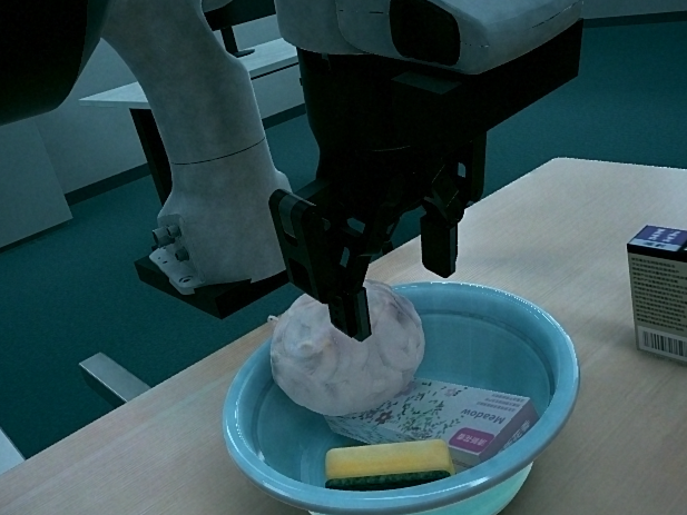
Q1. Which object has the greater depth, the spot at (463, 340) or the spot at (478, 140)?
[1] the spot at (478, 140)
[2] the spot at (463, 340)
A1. 2

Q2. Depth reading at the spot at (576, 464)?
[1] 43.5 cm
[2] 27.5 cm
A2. 1

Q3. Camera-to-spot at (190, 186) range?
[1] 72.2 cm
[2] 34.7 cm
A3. 1

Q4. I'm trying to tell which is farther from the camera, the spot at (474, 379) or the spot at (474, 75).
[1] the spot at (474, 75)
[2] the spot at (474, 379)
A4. 2

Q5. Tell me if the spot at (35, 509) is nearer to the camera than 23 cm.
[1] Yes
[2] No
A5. 2

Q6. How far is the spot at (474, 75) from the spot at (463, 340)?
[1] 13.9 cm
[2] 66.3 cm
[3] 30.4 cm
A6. 3

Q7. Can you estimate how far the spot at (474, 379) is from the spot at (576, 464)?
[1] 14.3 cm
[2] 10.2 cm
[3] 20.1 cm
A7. 2

